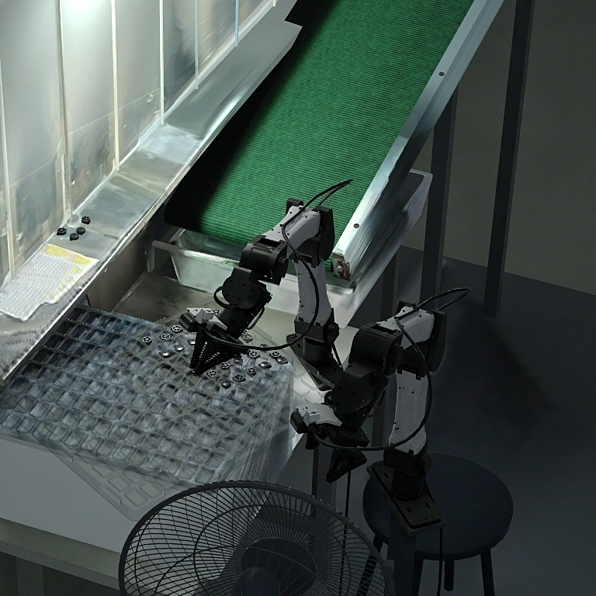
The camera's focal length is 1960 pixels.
How far is it from the spot at pixel x=304, y=131 over to the white paper sheet at x=41, y=288, in feet? Leave out the unit. 3
How far is the white paper sheet at x=41, y=288 from where the picture was taken, in feet? Leave out the unit. 13
What's the range from the camera to the spot at pixel x=304, y=131, in feet? Leave out the unit. 15
Is the spot at pixel x=375, y=25 at a shallower depth than the spot at pixel x=435, y=332? Return a boolean. False
I'd like to know the distance between the spot at pixel x=435, y=332 and the spot at pixel x=300, y=323. Measure in feet. Leave out the unit. 2
How far back from the lens is the spot at pixel x=330, y=121, in feet? Leave out the unit. 15
